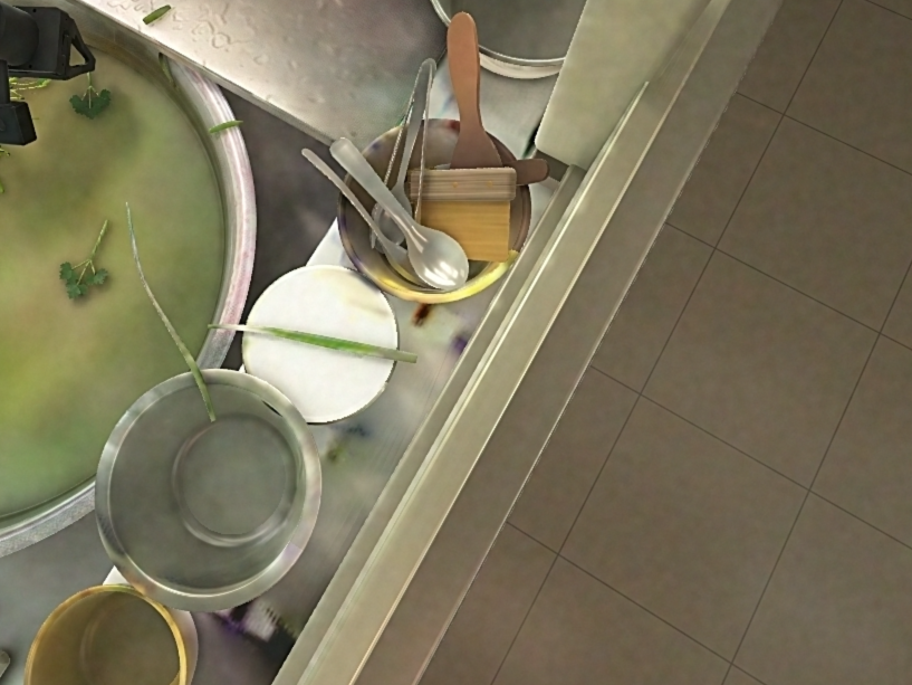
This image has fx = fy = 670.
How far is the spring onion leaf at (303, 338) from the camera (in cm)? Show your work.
Real size ~ 17.5 cm
Endpoints: (221, 324), (417, 358)
Apparent size = sqrt((417 - 221)**2 + (358 - 324)**2) = 199 px
Depth = focal length * real size / apparent size = 670 * 17.5 / 199 = 58.9 cm
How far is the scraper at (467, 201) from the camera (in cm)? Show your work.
Real size ~ 7.3 cm
Endpoints: (463, 251), (470, 168)
Apparent size = sqrt((470 - 463)**2 + (251 - 168)**2) = 83 px
Depth = focal length * real size / apparent size = 670 * 7.3 / 83 = 58.9 cm
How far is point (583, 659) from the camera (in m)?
1.41
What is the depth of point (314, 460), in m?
0.54
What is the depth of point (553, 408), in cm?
53.6
